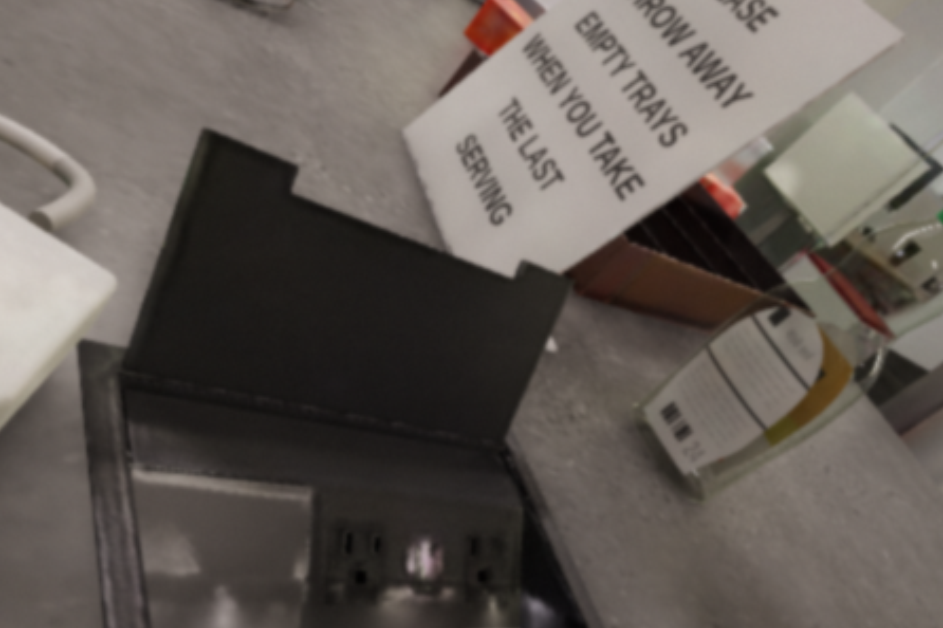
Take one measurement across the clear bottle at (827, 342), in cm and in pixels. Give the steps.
Physical size ≈ 7.6 cm
Endpoints: (785, 283), (864, 394)
Apparent size = √((864 − 785)² + (394 − 283)²) = 136 px
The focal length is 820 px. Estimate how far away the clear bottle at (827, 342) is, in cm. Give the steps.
Distance from the camera = focal length × physical size / apparent size = 820 × 7.6 / 136 = 45.8 cm
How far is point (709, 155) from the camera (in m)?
0.44
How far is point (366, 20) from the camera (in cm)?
74.4
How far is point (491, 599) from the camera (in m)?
0.38
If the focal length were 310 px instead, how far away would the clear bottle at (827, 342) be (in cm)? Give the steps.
Distance from the camera = focal length × physical size / apparent size = 310 × 7.6 / 136 = 17.3 cm
